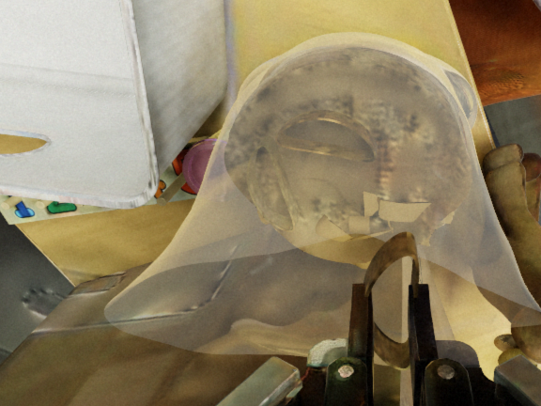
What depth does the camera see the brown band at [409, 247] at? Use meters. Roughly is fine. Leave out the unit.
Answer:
0.14
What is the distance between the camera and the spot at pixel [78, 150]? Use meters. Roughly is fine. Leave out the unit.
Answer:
0.33
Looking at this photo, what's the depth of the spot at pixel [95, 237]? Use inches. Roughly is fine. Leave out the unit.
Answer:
20
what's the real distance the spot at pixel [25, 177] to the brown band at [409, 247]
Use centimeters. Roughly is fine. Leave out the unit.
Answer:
23
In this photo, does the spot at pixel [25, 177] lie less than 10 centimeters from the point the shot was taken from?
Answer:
No.
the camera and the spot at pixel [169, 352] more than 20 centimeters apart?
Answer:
Yes.
